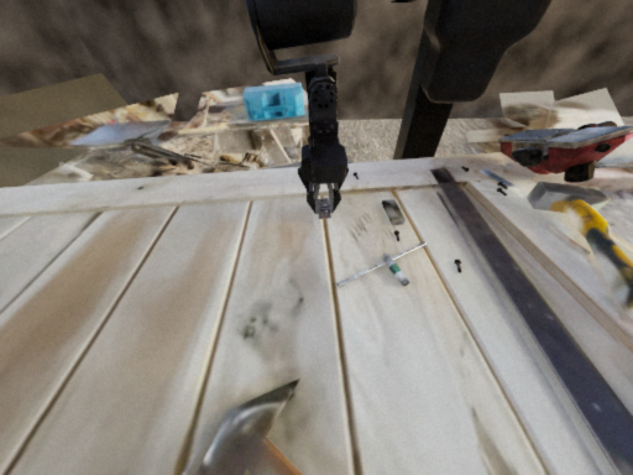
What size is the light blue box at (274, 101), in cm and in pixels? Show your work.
Actual span ≈ 42.7 cm
Edges: (244, 104), (302, 99)
Span in the image = sqrt((302 - 244)^2 + (104 - 99)^2) = 58 px
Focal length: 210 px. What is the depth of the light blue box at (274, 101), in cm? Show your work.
Distance from the camera = focal length * actual span / span in the image = 210 * 42.7 / 58 = 154.6 cm
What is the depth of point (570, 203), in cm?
42.0
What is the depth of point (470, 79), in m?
0.642
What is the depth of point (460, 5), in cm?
51.8
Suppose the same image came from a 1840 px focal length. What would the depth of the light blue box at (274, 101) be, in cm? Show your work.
Distance from the camera = focal length * actual span / span in the image = 1840 * 42.7 / 58 = 1354.6 cm
